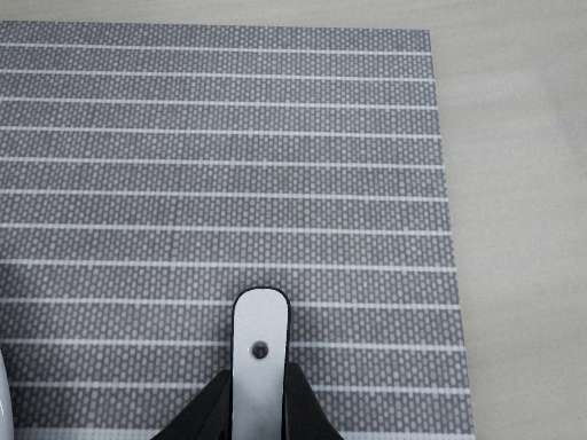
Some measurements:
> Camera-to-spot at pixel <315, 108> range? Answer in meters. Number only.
0.154
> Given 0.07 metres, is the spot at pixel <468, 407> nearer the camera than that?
No.
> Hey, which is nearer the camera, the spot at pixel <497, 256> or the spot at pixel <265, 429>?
spot at pixel <265, 429>
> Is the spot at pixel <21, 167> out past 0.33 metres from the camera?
No.
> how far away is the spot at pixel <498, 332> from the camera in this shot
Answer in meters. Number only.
0.131
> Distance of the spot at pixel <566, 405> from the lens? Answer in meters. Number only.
0.125
